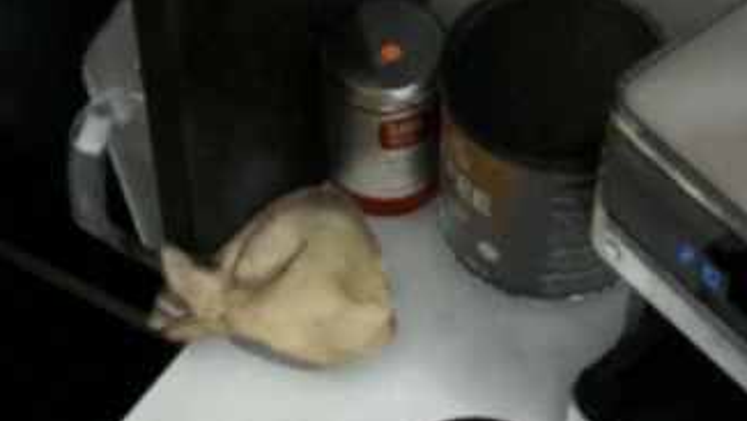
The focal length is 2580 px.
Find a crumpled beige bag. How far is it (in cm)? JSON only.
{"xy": [299, 247], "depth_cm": 180.9}
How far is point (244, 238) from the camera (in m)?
1.83
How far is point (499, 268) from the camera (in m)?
1.84
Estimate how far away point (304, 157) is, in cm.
191.1
